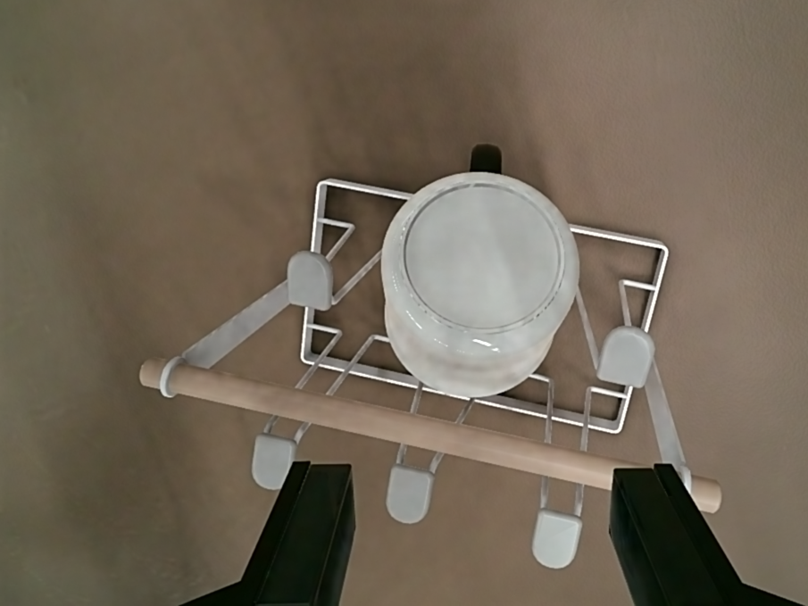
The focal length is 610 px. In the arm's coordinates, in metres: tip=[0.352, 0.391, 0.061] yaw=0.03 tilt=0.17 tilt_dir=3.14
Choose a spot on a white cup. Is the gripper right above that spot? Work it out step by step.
White cup: pixel (462, 322)
Going straight down, the gripper lands at: (506, 355)
Offset right in the picture ≈ -0.019 m
Offset up in the picture ≈ 0.014 m
Picture right, in the arm's axes = (cos(yaw), sin(yaw)) = (cos(0.03), sin(0.03)) = (1.000, 0.030)
Picture up, in the arm's axes = (-sin(yaw), cos(yaw)) = (-0.030, 1.000)
Move = offset right × picture right + offset up × picture up = -0.019 × (1.000, 0.030) + 0.014 × (-0.030, 1.000) = (-0.019, 0.013) m
Goal = tip + move = (0.352, 0.391) + (-0.019, 0.013) = (0.333, 0.404) m
Length of the move = √((-0.019)² + 0.013²) = 0.023 m
Lined up (within 0.02 m)? 0.023 ≥ 0.02, so no
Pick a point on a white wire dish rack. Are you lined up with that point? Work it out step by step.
White wire dish rack: pixel (552, 532)
Going straight down, the gripper lands at: (506, 355)
Offset right in the picture ≈ 0.020 m
Offset up in the picture ≈ -0.086 m
Picture right, in the arm's axes = (cos(yaw), sin(yaw)) = (cos(0.03), sin(0.03)) = (1.000, 0.030)
Picture up, in the arm's axes = (-sin(yaw), cos(yaw)) = (-0.030, 1.000)
Move = offset right × picture right + offset up × picture up = 0.020 × (1.000, 0.030) + (-0.086) × (-0.030, 1.000) = (0.023, -0.085) m
Goal = tip + move = (0.352, 0.391) + (0.023, -0.085) = (0.375, 0.306) m
Length of the move = √(0.023² + (-0.085)²) = 0.088 m
Lined up (within 0.02 m)? 0.088 ≥ 0.02, so no
